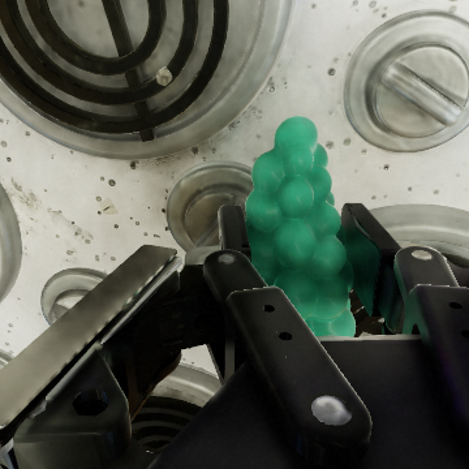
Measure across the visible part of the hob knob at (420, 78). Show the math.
Real size ≈ 3.5 cm
Endpoints: (420, 41), (420, 137)
Size in the image = 137 − 41 = 96 px
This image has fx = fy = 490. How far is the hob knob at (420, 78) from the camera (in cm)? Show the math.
Distance = focal length × real size ÷ size in the image = 490 × 3.5 ÷ 96 = 17.9 cm
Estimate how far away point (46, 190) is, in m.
0.235
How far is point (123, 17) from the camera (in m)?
0.183
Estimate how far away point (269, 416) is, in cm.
8.1
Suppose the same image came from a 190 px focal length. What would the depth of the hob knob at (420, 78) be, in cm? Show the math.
Distance = focal length × real size ÷ size in the image = 190 × 3.5 ÷ 96 = 6.9 cm
